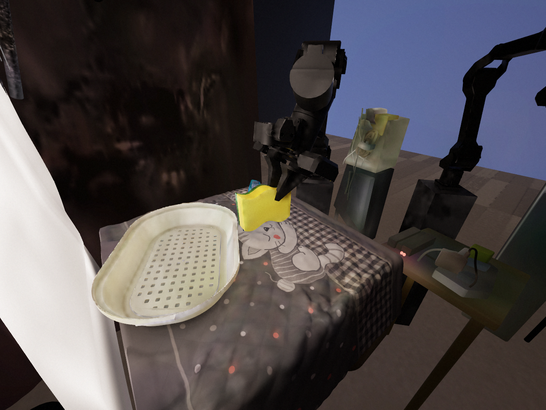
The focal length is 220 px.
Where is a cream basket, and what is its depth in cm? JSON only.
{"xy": [155, 279], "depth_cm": 39.0}
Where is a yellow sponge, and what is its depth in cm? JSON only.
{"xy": [258, 206], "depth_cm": 38.5}
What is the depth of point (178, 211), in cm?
53.3
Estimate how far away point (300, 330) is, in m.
0.318
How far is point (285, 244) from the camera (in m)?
0.496
